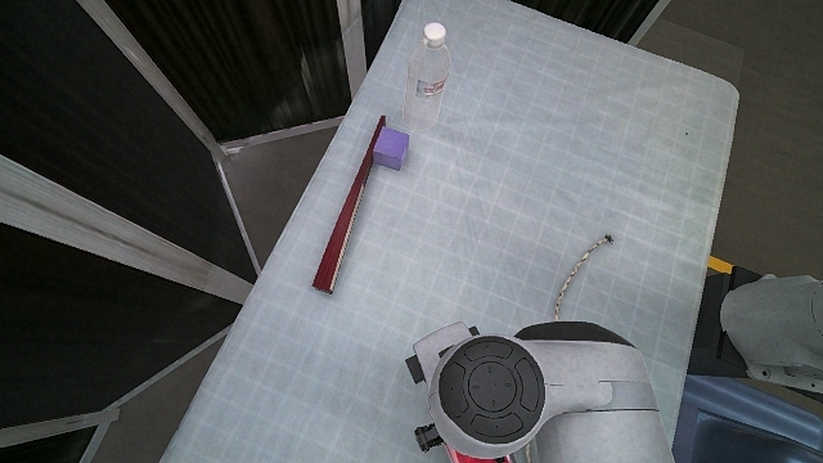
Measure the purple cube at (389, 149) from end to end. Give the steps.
Physical size: about 6.9 cm
Endpoints: (384, 167), (396, 131)
Size in the image = sqrt((396 - 384)^2 + (167 - 131)^2) = 38 px
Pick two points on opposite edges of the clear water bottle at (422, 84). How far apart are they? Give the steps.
Physical size: about 6.1 cm
Endpoints: (406, 81), (443, 90)
Size in the image = sqrt((443 - 406)^2 + (90 - 81)^2) = 38 px
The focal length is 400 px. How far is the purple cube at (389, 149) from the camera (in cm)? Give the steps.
Distance from the camera = focal length * physical size / size in the image = 400 * 6.9 / 38 = 72.6 cm
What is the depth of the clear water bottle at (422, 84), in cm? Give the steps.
Distance from the camera = focal length * physical size / size in the image = 400 * 6.1 / 38 = 64.2 cm
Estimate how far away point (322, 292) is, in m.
0.67
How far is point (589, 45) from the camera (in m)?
0.84
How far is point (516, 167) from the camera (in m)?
0.75
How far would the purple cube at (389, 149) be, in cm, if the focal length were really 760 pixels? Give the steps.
Distance from the camera = focal length * physical size / size in the image = 760 * 6.9 / 38 = 138.0 cm
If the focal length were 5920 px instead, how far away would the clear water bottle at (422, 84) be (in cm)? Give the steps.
Distance from the camera = focal length * physical size / size in the image = 5920 * 6.1 / 38 = 950.3 cm
